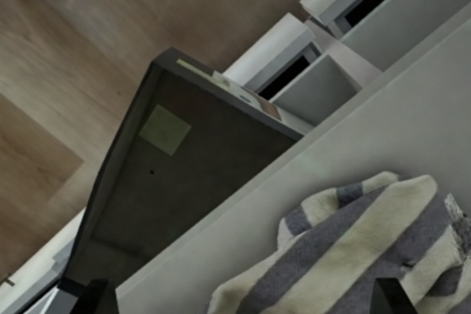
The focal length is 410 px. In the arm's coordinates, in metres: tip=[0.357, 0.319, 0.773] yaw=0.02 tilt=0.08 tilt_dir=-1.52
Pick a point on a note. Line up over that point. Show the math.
Note: pixel (164, 130)
Going straight down, the gripper lands at: (247, 30)
Gap right in the image ≈ -0.104 m
Gap up in the image ≈ -0.074 m
Image right, in the arm's axes = (cos(yaw), sin(yaw)) = (cos(0.02), sin(0.02)) = (1.000, 0.020)
Image up, in the arm's axes = (-sin(yaw), cos(yaw)) = (-0.020, 1.000)
Move = gap right * image right + gap up * image up = -0.104 * (1.000, 0.020) + (-0.074) * (-0.020, 1.000) = (-0.103, -0.076) m
Target = tip + move = (0.357, 0.319) + (-0.103, -0.076) = (0.254, 0.243) m
Distance to move = sqrt((-0.103)^2 + (-0.076)^2) = 0.128 m
Lined up before the move (within 0.02 m)? 0.128 >= 0.02, so no
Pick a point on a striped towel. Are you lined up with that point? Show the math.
Striped towel: pixel (376, 225)
Going straight down, the gripper lands at: (247, 30)
Gap right in the image ≈ 0.089 m
Gap up in the image ≈ -0.052 m
Image right, in the arm's axes = (cos(yaw), sin(yaw)) = (cos(0.02), sin(0.02)) = (1.000, 0.020)
Image up, in the arm's axes = (-sin(yaw), cos(yaw)) = (-0.020, 1.000)
Move = gap right * image right + gap up * image up = 0.089 * (1.000, 0.020) + (-0.052) * (-0.020, 1.000) = (0.090, -0.050) m
Target = tip + move = (0.357, 0.319) + (0.090, -0.050) = (0.447, 0.269) m
Distance to move = sqrt(0.090^2 + (-0.050)^2) = 0.103 m
Lined up (within 0.02 m)? 0.103 >= 0.02, so no
